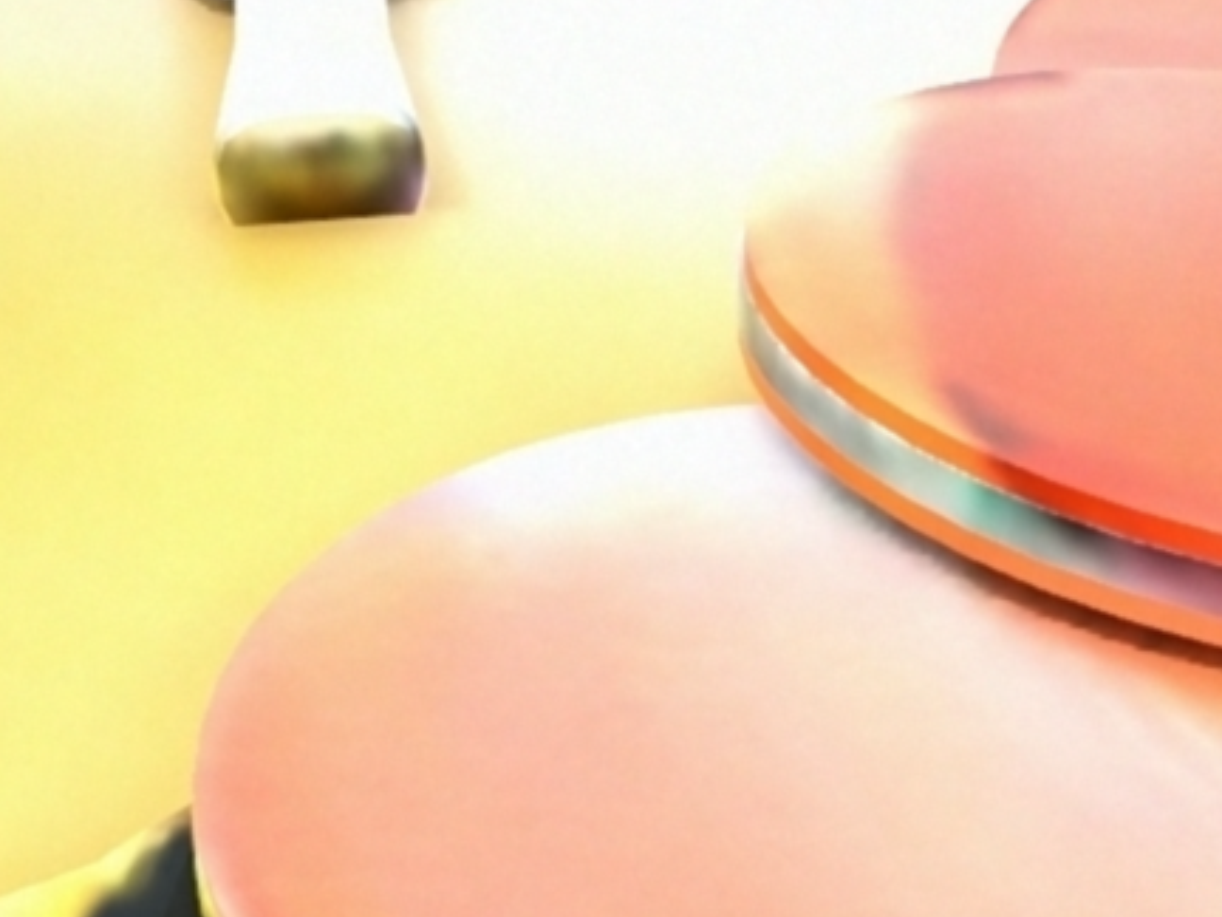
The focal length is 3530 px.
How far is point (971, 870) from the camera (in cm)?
35.4
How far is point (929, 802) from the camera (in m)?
0.364
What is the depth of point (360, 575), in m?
0.401
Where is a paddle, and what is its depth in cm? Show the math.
Position in the image: (289, 134)
Edge pixels: (224, 106), (406, 95)
Apparent span = √((406 − 224)² + (106 − 95)²) = 182 px
Actual span ≈ 2.7 cm
Depth = focal length × actual span ÷ apparent span = 3530 × 2.7 ÷ 182 = 52.4 cm
